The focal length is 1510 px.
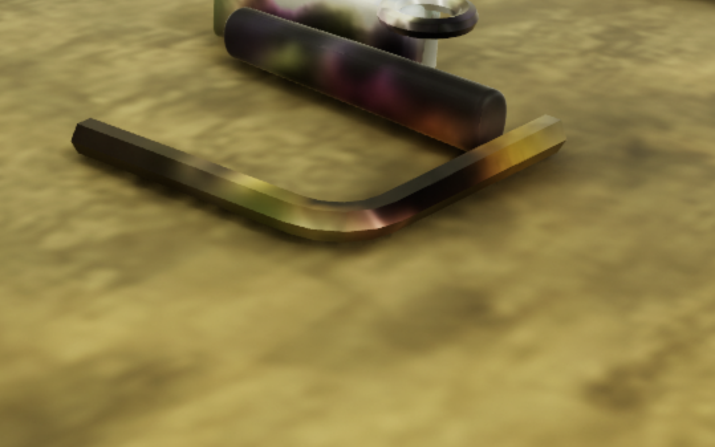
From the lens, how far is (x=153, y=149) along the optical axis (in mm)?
272

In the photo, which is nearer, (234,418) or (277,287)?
(234,418)

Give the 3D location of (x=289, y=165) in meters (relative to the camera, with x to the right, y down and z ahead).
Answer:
(-0.013, -0.011, 0.286)

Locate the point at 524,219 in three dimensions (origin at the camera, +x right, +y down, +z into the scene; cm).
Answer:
(3.0, -0.1, 27.0)

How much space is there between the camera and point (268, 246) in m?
0.255

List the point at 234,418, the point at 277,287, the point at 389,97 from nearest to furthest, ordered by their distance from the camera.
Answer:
the point at 234,418 → the point at 277,287 → the point at 389,97

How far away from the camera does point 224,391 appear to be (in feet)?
0.701

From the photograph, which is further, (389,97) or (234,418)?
(389,97)

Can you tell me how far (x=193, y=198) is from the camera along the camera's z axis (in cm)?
27.0

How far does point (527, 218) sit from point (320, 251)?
4.1 cm

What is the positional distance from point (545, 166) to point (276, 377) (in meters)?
0.094

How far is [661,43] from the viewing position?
36.3 cm

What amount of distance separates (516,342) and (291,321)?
35 millimetres

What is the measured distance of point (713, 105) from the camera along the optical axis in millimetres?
327

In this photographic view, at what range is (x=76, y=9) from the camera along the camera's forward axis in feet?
1.181

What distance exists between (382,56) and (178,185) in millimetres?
58

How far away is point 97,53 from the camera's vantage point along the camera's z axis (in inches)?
13.14
